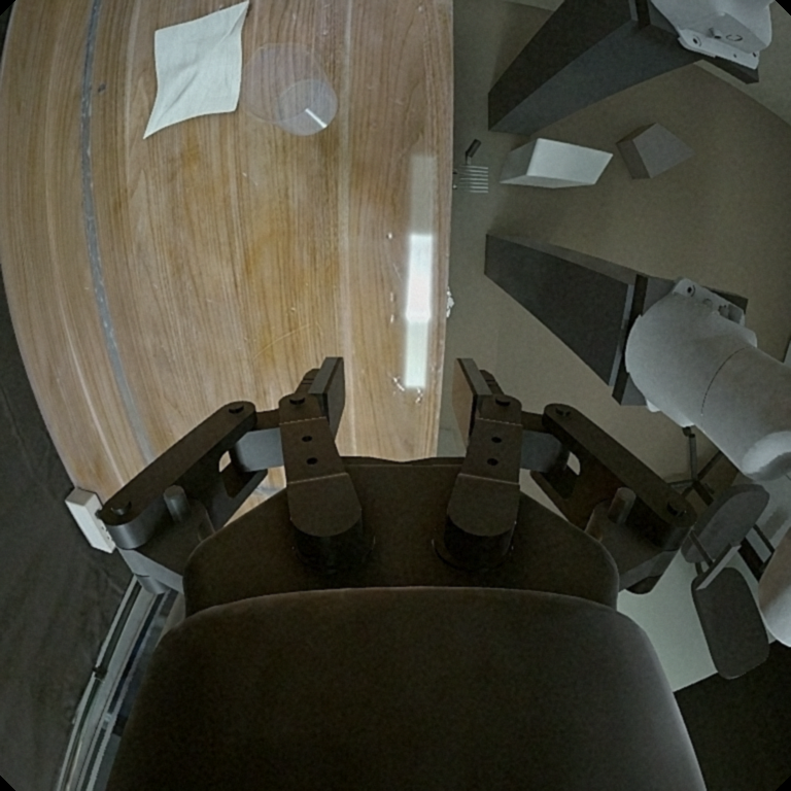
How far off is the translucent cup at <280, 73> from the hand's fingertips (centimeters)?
Around 34.4 cm, I'd say.

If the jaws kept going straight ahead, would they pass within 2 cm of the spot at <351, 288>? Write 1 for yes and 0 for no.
0

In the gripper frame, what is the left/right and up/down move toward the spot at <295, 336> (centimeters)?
Move 12.0 cm left and 6.5 cm down.

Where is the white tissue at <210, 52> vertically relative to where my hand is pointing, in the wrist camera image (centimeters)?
29.1 cm up relative to the gripper axis.

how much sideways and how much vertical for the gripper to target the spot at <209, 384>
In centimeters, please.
It needs 25.0 cm left and 12.9 cm down.

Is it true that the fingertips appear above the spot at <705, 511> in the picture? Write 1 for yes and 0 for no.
1.

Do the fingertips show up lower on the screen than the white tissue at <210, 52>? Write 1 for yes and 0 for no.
1.

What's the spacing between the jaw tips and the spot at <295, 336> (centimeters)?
31.0 cm from the fingertips.

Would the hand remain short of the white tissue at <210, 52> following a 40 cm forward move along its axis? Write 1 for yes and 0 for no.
0

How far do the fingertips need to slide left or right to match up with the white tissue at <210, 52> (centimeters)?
It's 20.7 cm left.

